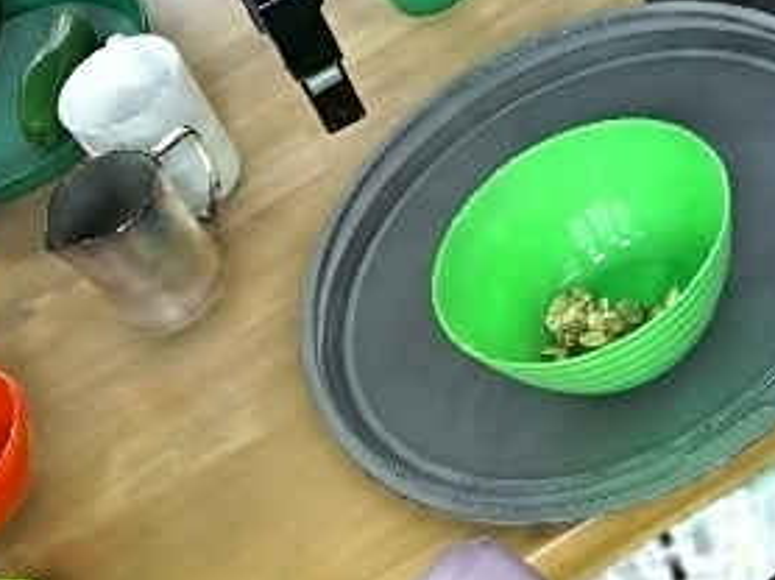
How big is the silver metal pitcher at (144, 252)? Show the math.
Physical size ≈ 10.2 cm
Edges: (108, 151), (173, 331)
Size in the image = √((173 − 108)² + (331 − 151)²) = 191 px
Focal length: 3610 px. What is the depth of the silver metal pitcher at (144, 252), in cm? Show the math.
Depth = focal length × physical size / size in the image = 3610 × 10.2 / 191 = 192.8 cm
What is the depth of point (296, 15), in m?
1.726
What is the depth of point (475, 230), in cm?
181.4
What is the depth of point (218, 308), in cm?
194.1
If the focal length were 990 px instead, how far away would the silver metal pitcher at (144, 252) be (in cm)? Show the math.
Depth = focal length × physical size / size in the image = 990 × 10.2 / 191 = 52.9 cm
